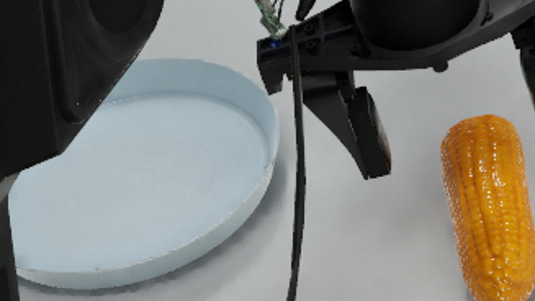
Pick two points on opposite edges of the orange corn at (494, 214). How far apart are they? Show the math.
Actual size ≈ 4.2 cm
Edge pixels: (451, 220), (531, 210)
Size in the image = √((531 − 451)² + (220 − 210)²) = 81 px
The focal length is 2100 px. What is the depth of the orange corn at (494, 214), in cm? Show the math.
Depth = focal length × actual size / size in the image = 2100 × 4.2 / 81 = 108.9 cm
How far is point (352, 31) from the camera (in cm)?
96.2
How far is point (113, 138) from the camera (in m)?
1.19
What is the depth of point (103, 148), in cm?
118.0
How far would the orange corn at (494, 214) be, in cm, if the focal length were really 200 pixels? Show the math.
Depth = focal length × actual size / size in the image = 200 × 4.2 / 81 = 10.4 cm
